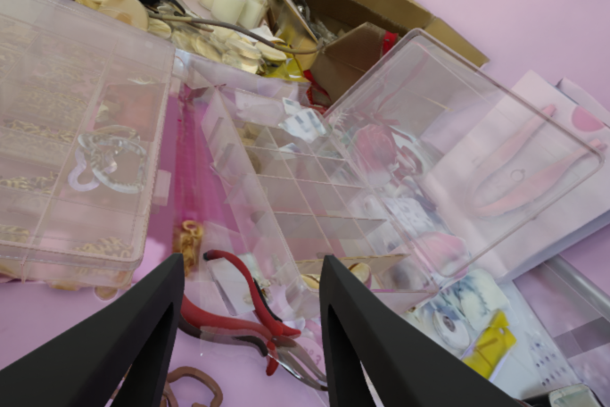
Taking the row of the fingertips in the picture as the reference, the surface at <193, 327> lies below it.
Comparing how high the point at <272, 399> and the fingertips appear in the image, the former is lower.
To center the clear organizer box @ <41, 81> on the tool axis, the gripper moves 171 millimeters to the left and 11 millimeters up.
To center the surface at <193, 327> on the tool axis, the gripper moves 45 millimeters to the left and 117 millimeters down.
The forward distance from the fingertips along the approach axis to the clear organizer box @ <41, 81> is 196 millimeters.
